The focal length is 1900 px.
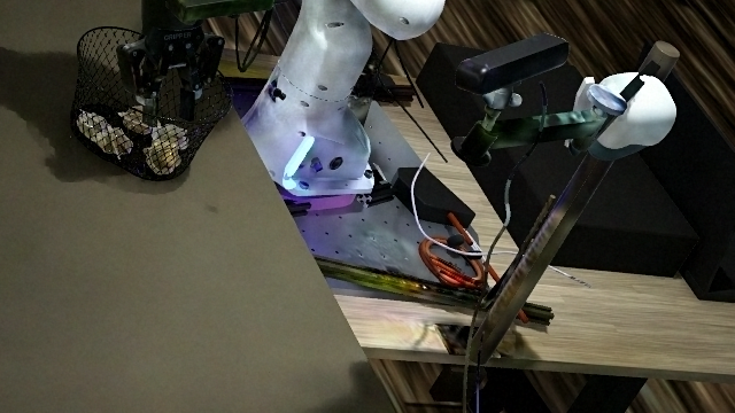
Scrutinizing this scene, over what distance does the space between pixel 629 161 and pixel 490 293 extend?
0.547m

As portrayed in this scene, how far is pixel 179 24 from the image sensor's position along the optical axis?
2.205 metres

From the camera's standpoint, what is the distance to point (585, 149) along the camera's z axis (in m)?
2.149

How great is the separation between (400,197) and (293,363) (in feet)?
2.470

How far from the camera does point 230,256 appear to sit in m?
2.246

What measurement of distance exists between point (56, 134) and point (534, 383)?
1920mm

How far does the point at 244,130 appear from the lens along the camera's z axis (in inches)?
97.81

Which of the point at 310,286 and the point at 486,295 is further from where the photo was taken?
the point at 486,295

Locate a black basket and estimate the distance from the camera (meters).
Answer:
(85, 142), 2.295 meters

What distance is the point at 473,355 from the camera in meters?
2.623

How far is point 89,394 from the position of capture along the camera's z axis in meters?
1.946

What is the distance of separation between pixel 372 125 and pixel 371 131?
0.019 metres

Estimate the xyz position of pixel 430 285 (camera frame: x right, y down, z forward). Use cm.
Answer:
(8.8, 11.1, 268.1)

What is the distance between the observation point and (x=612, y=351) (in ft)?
9.210

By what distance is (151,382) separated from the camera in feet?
6.571

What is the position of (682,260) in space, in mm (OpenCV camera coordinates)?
(504, 87, 3035)

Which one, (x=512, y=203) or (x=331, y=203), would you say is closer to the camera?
(x=331, y=203)

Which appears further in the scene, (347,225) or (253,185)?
(347,225)
